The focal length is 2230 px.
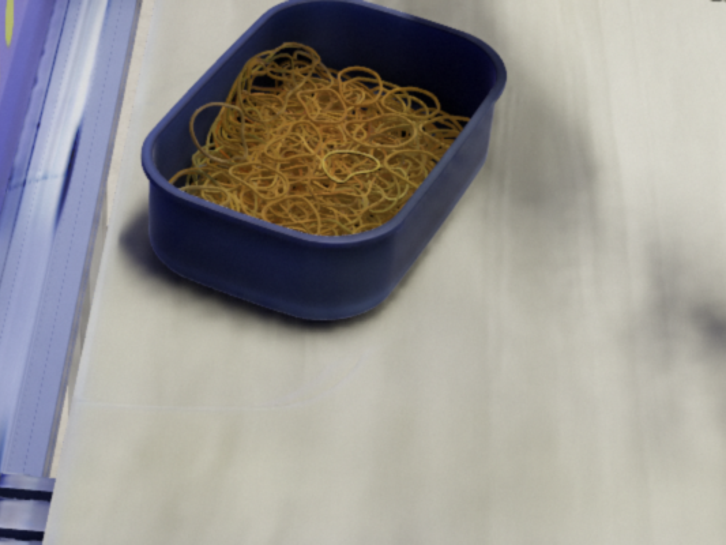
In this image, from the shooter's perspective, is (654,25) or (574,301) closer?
(574,301)

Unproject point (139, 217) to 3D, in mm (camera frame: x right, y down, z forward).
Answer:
(-137, -34, 1366)

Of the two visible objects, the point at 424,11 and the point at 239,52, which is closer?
the point at 239,52

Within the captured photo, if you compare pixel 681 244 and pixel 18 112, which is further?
pixel 18 112

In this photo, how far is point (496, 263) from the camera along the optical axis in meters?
1.36

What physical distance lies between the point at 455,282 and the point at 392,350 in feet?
0.25

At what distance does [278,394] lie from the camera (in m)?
1.25

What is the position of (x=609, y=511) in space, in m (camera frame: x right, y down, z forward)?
(0.133, 0.129, 1.198)

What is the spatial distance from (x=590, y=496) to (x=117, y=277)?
0.31m

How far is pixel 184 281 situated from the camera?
52.02 inches

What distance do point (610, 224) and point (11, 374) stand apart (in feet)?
1.26

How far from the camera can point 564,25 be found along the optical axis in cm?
157.6

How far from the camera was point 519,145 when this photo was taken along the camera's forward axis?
145.7cm

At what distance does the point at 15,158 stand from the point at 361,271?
31.6 centimetres

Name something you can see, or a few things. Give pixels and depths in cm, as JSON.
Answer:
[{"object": "dark blue container", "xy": [439, 59], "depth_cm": 144.3}]

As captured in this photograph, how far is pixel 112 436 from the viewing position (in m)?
1.21

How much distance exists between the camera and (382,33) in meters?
1.45

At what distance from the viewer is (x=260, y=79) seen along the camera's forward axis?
4.739ft
